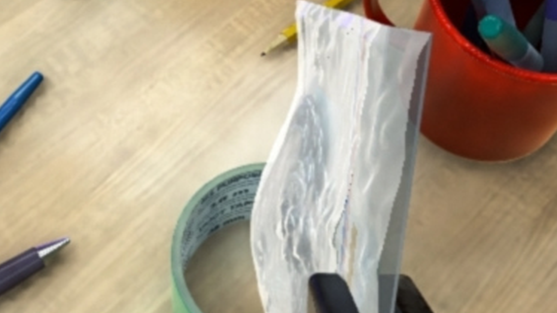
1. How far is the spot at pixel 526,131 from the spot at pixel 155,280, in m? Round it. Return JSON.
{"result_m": 0.18}
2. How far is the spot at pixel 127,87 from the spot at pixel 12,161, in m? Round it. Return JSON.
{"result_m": 0.07}
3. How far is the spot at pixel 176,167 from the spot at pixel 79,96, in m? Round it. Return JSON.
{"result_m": 0.06}
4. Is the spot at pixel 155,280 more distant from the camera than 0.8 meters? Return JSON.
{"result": false}
